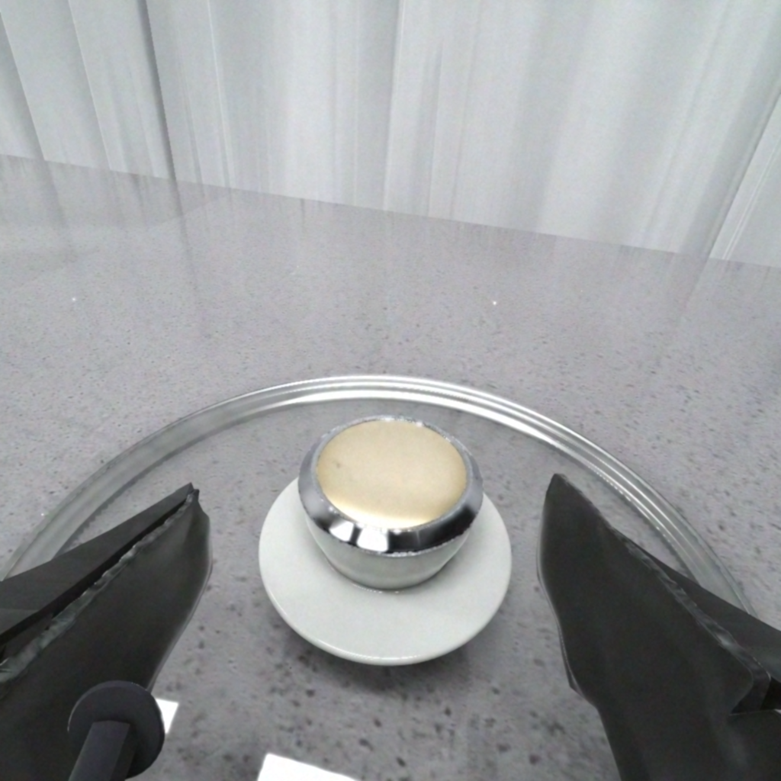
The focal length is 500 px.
Q1. Sideways adjustment for the spot at (31, 526)?
Options: left 0.126 m | right 0.126 m
A1. left 0.126 m

Q2. How much lateral travel brings the tool tip in line with the spot at (86, 437)?
Options: right 0.130 m | left 0.130 m
A2. left 0.130 m

Q3. Relative to the gripper, how far over to the left or right is the spot at (472, 353)?
Options: right 0.052 m | left 0.052 m
A3. right 0.052 m

